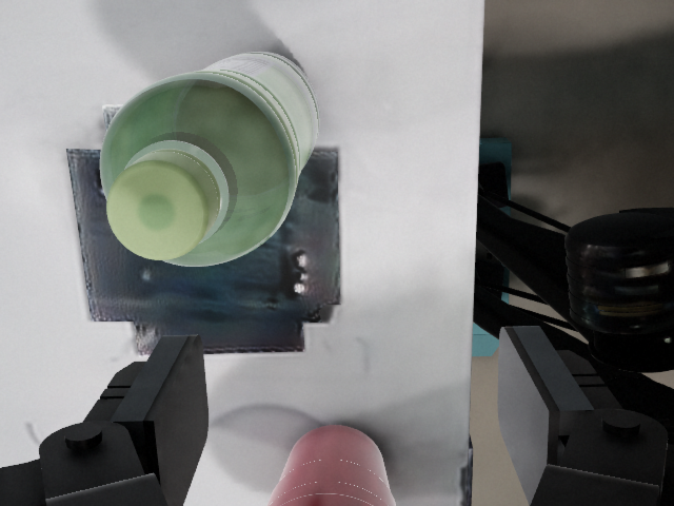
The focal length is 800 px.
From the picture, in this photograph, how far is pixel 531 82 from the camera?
115.7 centimetres

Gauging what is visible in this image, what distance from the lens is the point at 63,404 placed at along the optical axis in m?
0.486

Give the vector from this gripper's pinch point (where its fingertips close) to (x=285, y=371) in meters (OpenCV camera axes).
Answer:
(-0.033, 0.045, 0.321)

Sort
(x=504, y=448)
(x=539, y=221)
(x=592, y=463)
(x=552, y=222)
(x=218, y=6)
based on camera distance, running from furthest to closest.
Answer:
1. (x=504, y=448)
2. (x=539, y=221)
3. (x=552, y=222)
4. (x=218, y=6)
5. (x=592, y=463)

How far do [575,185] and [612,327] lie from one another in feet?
1.781

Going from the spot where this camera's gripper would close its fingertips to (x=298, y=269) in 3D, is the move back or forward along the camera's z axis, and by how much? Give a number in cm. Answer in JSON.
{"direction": "forward", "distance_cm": 30.2}

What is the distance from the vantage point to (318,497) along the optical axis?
0.387m

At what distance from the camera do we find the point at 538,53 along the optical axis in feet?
3.757

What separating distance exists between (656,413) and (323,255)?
43.2 centimetres

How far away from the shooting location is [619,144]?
117.8 centimetres

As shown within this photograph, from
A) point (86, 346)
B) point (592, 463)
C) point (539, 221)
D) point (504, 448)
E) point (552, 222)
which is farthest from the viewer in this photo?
point (504, 448)

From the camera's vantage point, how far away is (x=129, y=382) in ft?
0.461

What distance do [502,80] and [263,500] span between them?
2.695 ft

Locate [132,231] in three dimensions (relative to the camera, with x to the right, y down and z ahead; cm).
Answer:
(-5.7, -0.6, 22.2)

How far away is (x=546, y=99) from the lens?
1.163 metres

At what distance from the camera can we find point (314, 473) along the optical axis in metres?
0.416

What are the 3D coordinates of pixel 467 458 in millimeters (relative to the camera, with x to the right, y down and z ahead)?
(79, 124, 486)

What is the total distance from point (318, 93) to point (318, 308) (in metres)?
0.121

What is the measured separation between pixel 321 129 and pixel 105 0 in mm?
130

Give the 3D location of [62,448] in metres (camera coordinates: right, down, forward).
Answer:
(-0.037, 0.027, 0.109)

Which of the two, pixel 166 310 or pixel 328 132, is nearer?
pixel 328 132

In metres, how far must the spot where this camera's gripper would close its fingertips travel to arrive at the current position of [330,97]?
0.294

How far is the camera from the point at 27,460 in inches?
19.63

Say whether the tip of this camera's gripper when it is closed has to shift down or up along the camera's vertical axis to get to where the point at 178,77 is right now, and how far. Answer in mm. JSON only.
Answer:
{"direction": "up", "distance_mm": 82}

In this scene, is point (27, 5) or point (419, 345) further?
point (419, 345)

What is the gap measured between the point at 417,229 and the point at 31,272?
8.76 inches

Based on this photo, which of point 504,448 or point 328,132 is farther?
point 504,448
